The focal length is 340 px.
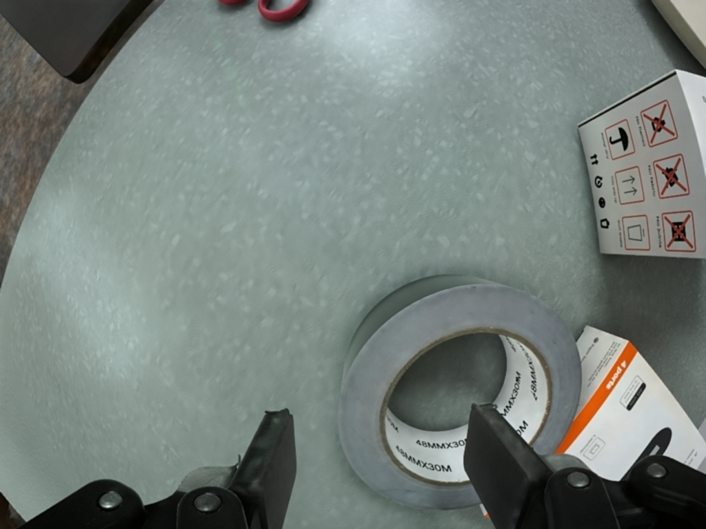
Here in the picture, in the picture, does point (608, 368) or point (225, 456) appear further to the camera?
point (225, 456)

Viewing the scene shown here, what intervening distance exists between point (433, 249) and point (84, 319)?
0.781ft

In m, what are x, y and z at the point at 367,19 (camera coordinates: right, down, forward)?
(0.009, -0.151, 0.170)

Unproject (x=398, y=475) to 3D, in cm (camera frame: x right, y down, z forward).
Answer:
(2.1, 9.7, 13.4)

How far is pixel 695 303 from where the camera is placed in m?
0.174

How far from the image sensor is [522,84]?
0.170 metres

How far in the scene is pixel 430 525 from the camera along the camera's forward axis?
0.188 meters

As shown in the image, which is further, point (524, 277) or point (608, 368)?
point (524, 277)

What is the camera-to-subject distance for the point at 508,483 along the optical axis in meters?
0.061

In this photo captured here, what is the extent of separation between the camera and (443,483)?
0.438 ft

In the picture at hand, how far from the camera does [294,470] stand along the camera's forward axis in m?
0.087

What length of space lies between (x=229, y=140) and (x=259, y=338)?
114 millimetres

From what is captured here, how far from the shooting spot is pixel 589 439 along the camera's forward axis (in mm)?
139

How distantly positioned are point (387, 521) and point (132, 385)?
0.200m

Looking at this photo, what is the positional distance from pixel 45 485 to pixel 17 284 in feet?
0.748

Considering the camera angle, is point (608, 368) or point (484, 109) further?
point (484, 109)

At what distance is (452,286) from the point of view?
13.2 centimetres
